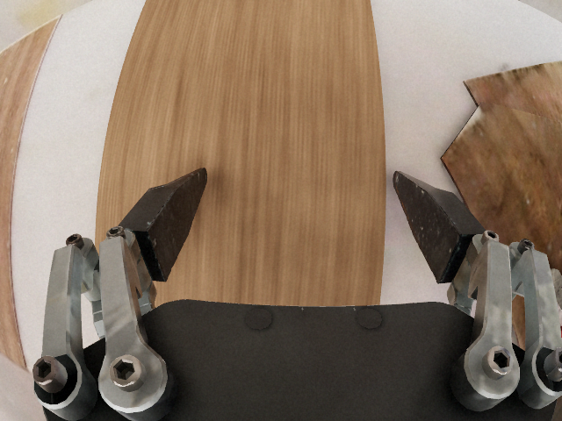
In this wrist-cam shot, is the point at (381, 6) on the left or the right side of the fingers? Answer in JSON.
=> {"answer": "right"}
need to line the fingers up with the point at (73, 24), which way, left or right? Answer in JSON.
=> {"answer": "left"}
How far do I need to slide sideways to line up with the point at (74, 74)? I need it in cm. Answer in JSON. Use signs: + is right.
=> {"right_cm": -16.5}
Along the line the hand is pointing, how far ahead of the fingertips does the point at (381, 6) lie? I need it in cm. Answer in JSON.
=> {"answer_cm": 5.9}
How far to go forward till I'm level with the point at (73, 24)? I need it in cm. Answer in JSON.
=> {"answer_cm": 8.9}
